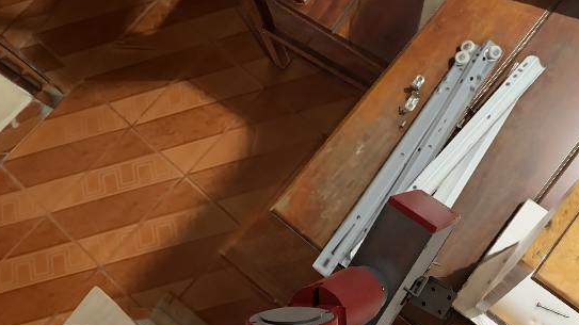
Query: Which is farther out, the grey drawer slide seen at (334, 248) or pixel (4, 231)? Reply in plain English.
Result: The more distant is pixel (4, 231).
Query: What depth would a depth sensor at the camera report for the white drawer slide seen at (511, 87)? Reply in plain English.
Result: The white drawer slide seen at (511, 87) sits about 0.84 m away.
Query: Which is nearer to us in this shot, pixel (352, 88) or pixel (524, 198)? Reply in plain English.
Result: Pixel (524, 198) is nearer the lens.
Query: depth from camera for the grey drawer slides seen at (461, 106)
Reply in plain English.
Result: Maybe 0.85 m.
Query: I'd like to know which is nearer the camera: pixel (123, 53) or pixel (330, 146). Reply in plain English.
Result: The nearer one is pixel (330, 146).
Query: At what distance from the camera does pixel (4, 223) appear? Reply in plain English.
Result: About 1.75 m.
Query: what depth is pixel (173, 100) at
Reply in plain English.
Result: Close to 1.78 m.
